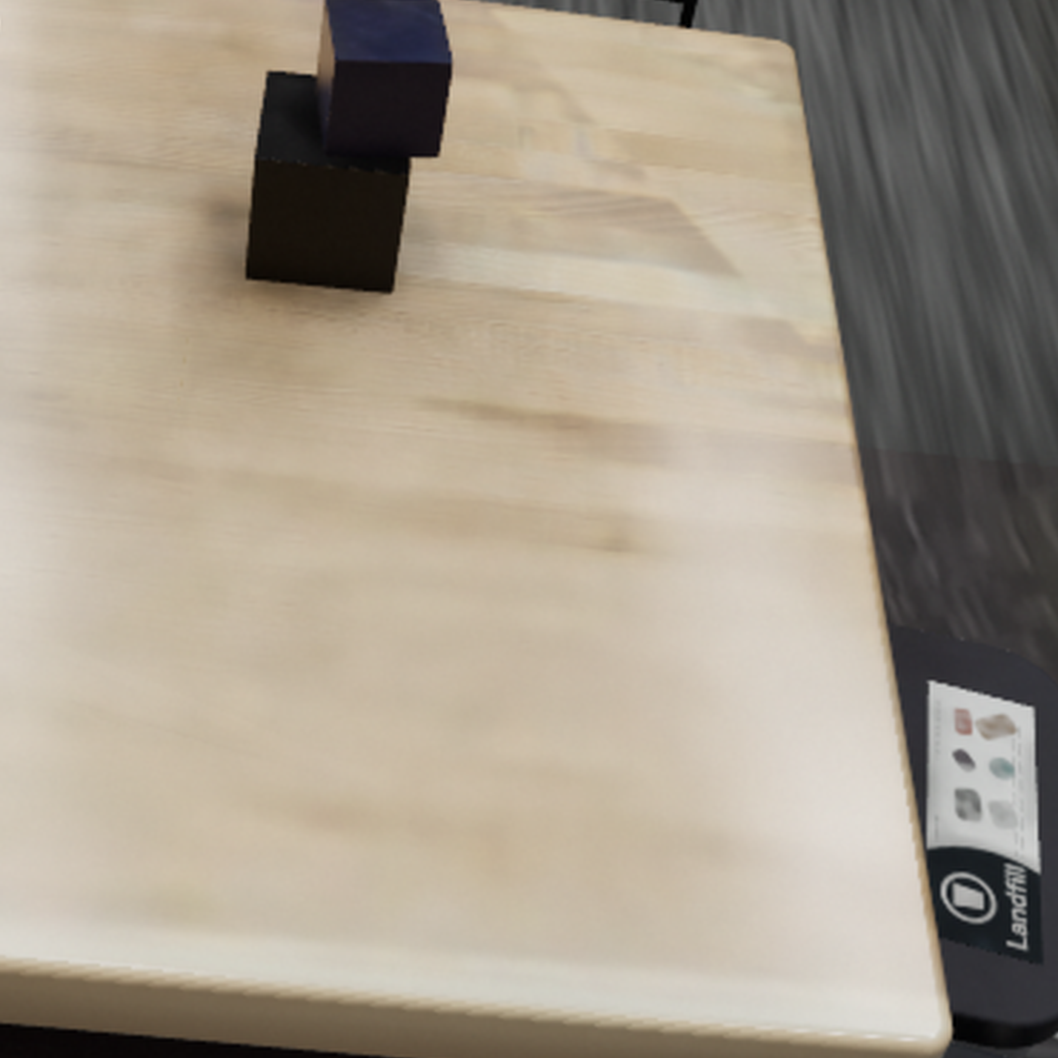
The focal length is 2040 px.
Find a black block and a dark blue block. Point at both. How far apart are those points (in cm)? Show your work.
Black block: pixel (321, 224), depth ~ 88.1 cm
Dark blue block: pixel (370, 112), depth ~ 85.2 cm
Gap in the image plane ~ 5.0 cm
Depth gap = 88.1 - 85.2 = 2.9 cm
Straight-line distance = sqrt(gap in the image plane**2 + depth gap**2) = sqrt(5.0**2 + 2.9**2) = 5.8 cm
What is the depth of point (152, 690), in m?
0.729
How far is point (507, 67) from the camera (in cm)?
105.4
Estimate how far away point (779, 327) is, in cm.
92.9
